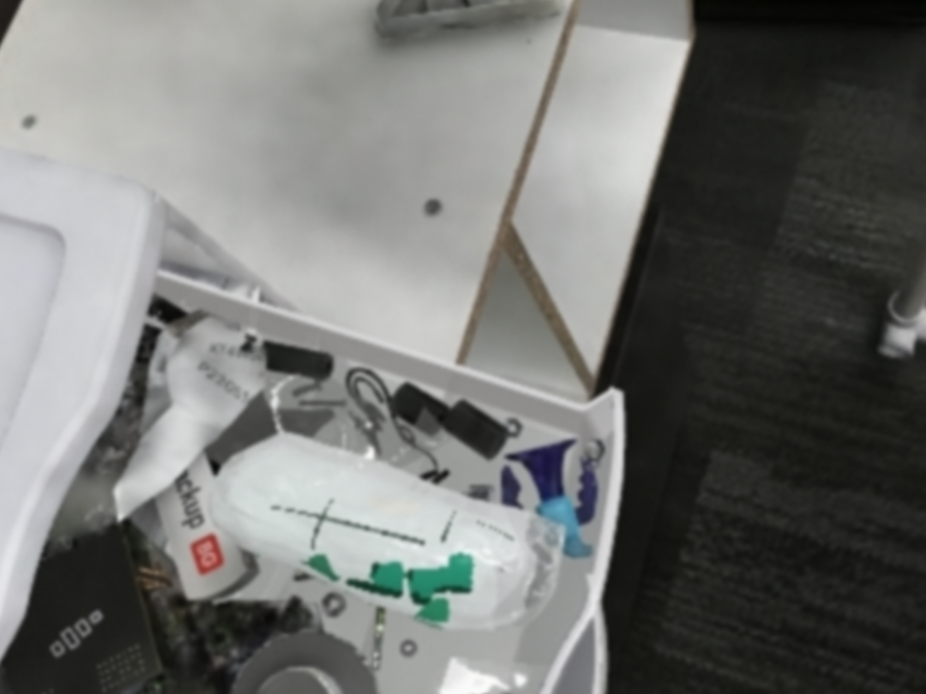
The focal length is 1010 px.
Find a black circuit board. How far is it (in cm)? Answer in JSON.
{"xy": [82, 651], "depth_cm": 28.2}
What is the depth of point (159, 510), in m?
0.298
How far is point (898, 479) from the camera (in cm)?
119.7
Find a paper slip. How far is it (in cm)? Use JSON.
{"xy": [205, 363], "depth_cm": 30.7}
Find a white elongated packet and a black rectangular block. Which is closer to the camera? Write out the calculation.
White elongated packet: at (334, 529), depth ≈ 26.5 cm
Black rectangular block: at (492, 440), depth ≈ 29.4 cm
Compare the depths: 26.5 < 29.4
Closer: white elongated packet
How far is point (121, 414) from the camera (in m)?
0.324
